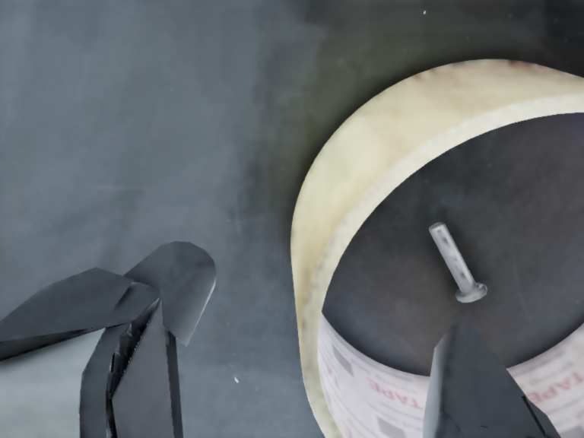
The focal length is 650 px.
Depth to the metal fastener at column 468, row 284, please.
Around 16.3 cm

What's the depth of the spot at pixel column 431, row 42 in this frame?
Around 14.9 cm

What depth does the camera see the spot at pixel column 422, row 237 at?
Around 16.4 cm

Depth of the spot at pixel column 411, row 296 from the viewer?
Around 16.9 cm

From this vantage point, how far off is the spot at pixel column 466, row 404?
Around 9.1 cm

